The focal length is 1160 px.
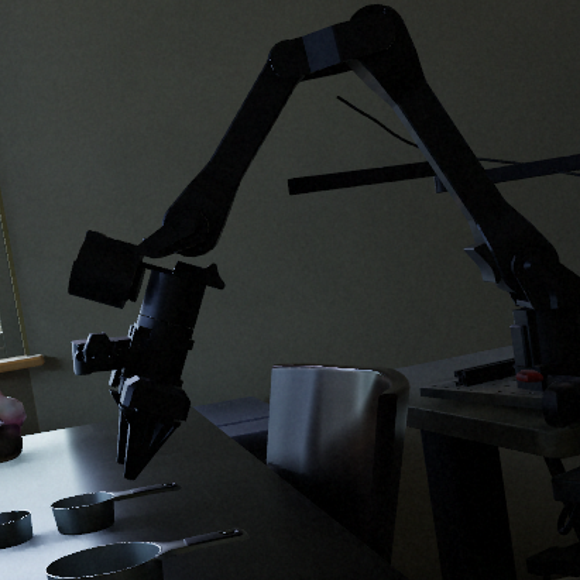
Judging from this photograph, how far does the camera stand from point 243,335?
2.586 meters

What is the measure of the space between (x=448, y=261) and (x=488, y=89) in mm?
400

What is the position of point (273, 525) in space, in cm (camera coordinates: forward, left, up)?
(105.1, 1.5, -21.5)

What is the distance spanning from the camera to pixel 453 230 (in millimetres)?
2695

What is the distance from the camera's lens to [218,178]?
1137 millimetres

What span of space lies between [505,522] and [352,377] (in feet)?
0.938

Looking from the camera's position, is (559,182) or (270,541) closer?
(270,541)

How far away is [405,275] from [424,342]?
15.8 centimetres

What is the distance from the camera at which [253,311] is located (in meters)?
2.591

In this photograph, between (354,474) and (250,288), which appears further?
(250,288)

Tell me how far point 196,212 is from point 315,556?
36.3 cm

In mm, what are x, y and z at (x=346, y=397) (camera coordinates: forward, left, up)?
(1250, -60, -115)

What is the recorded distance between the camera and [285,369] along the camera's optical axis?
53.78 inches

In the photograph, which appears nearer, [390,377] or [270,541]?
[270,541]

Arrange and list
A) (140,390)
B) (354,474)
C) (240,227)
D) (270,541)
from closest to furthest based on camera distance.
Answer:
(270,541)
(140,390)
(354,474)
(240,227)

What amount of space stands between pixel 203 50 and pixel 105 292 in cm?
152.1

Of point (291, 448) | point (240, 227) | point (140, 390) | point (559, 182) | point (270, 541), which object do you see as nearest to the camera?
point (270, 541)

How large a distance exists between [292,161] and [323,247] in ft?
0.666

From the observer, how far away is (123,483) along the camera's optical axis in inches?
53.67

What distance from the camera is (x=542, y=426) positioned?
106.9 cm

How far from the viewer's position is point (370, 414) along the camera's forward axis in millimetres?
1181

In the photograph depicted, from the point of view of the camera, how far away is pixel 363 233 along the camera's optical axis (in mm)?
2647

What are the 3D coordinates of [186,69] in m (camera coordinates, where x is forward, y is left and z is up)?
(2.554, 0.225, 0.478)
